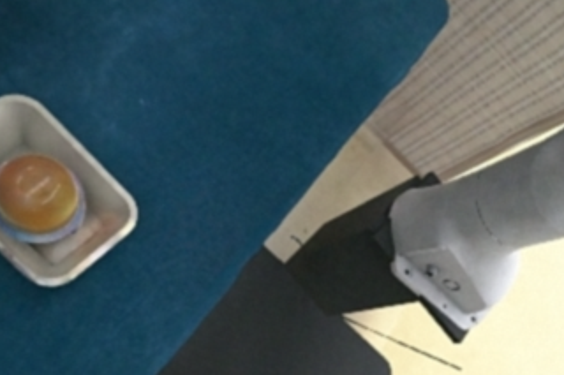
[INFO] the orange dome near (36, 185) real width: 88 mm
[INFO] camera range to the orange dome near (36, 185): 403 mm
